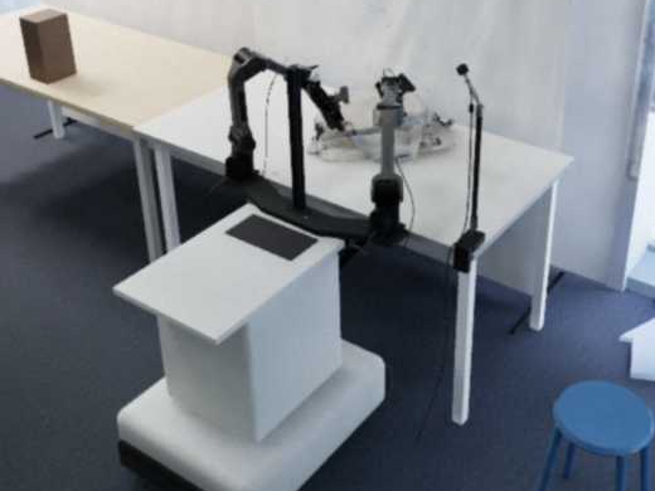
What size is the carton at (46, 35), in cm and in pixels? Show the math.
True size ≈ 30.4 cm
Endpoints: (41, 10), (55, 81)
Apparent size = √((55 - 41)² + (81 - 10)²) = 72 px
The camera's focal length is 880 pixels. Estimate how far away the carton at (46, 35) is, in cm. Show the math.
Depth = focal length × true size / apparent size = 880 × 30.4 / 72 = 371.6 cm
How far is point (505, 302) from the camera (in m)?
3.62
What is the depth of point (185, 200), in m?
4.33
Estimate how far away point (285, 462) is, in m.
2.58
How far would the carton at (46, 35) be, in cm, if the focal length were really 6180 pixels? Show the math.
Depth = focal length × true size / apparent size = 6180 × 30.4 / 72 = 2609.3 cm
